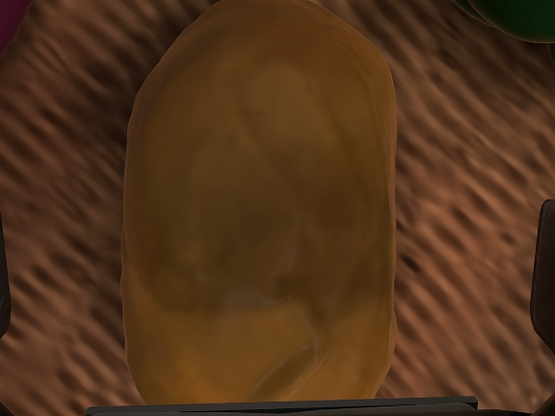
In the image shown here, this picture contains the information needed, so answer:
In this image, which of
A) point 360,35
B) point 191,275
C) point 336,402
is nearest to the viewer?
point 336,402

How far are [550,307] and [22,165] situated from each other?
117mm

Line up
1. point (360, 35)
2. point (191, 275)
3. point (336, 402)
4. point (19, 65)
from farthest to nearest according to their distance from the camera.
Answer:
point (19, 65)
point (360, 35)
point (191, 275)
point (336, 402)

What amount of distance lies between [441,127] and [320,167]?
0.068m

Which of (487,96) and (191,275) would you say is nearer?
(191,275)

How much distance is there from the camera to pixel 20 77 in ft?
0.562

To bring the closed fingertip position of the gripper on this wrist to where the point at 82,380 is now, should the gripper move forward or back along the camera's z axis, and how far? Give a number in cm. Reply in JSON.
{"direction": "forward", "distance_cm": 3.8}

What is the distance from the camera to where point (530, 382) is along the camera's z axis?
0.575 ft

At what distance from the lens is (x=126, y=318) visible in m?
0.128

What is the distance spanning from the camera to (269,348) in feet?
0.374

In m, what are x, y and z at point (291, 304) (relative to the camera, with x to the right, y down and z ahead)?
(0.002, 0.014, 0.111)

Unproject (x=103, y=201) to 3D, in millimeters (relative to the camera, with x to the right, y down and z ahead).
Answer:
(-40, -1, 172)

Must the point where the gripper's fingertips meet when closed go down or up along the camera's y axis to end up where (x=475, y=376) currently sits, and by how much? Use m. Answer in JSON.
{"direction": "down", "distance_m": 0.033}

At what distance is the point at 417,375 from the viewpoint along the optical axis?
6.87 inches

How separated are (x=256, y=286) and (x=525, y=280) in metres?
0.088

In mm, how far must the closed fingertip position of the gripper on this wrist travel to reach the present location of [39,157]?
67

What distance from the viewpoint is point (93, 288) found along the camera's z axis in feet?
0.565

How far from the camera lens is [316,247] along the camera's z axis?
0.113 metres

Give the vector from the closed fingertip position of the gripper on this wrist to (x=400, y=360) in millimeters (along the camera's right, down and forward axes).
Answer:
(30, 29, 39)

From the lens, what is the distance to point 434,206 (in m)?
0.173

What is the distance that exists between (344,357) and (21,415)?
3.53 inches

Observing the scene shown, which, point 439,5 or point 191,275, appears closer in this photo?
point 191,275

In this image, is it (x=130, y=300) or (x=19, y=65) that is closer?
(x=130, y=300)

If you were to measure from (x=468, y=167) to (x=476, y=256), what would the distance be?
21 millimetres

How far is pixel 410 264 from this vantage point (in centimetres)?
17.4

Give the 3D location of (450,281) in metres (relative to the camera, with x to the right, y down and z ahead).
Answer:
(0.040, 0.017, 0.174)
